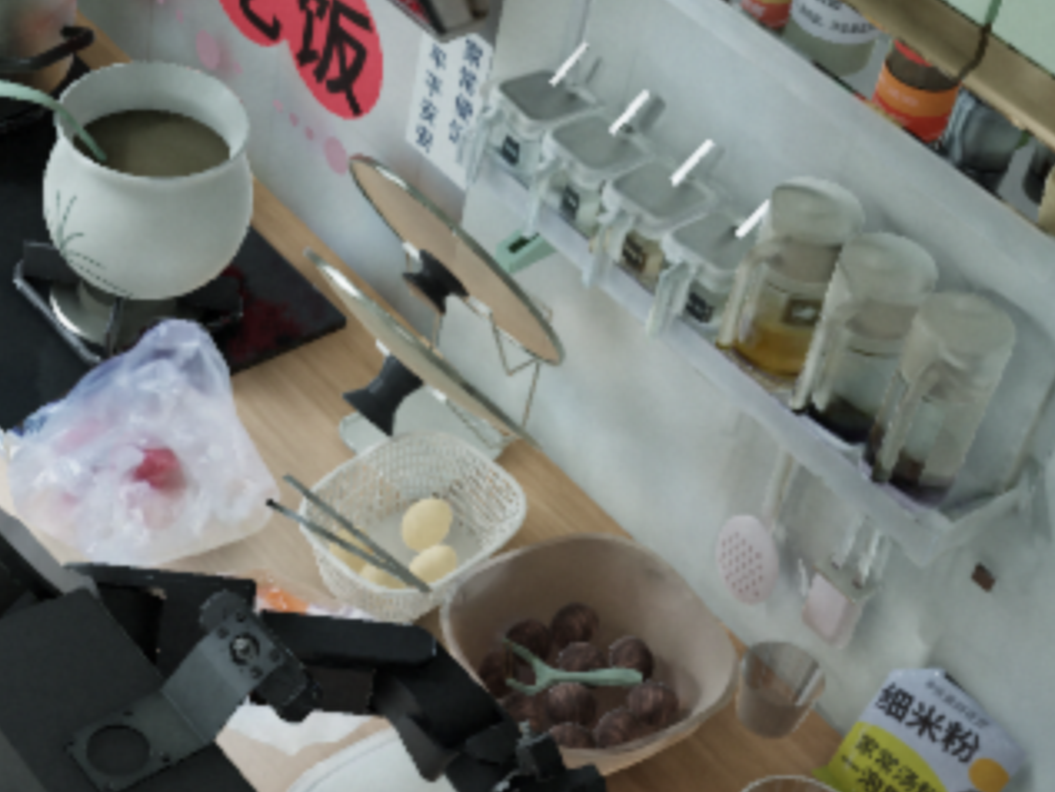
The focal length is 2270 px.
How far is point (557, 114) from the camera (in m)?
2.05
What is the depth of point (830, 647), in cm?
206.7
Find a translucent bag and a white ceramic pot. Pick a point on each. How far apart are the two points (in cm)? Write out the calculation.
Translucent bag: at (144, 477), depth ≈ 216.6 cm
White ceramic pot: at (138, 234), depth ≈ 229.7 cm
Offset in the image plane ≈ 24.2 cm
Depth offset = 229.7 − 216.6 = 13.1 cm
Total distance = √(offset in the image plane² + depth offset²) = √(24.2² + 13.1²) = 27.5 cm
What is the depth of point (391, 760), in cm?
205.8
